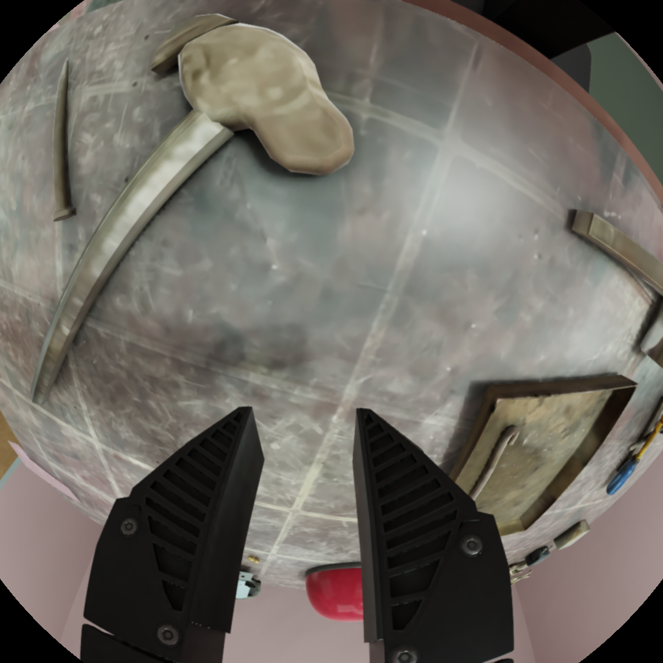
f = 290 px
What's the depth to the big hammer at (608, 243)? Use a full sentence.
The big hammer at (608, 243) has a depth from the camera of 10.2 cm.

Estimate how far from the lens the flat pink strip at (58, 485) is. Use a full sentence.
Relative to the camera, the flat pink strip at (58, 485) sits at a depth of 28.8 cm.

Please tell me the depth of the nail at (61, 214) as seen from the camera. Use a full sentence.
The range from the camera to the nail at (61, 214) is 10.2 cm.

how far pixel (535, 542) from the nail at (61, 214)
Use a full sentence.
The direct distance between pixel (535, 542) and the nail at (61, 214) works out to 79.1 cm.

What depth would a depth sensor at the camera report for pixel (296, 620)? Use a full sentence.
Relative to the camera, pixel (296, 620) sits at a depth of 103.5 cm.

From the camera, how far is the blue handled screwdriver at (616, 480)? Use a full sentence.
Measured from the camera, the blue handled screwdriver at (616, 480) is 24.1 cm away.

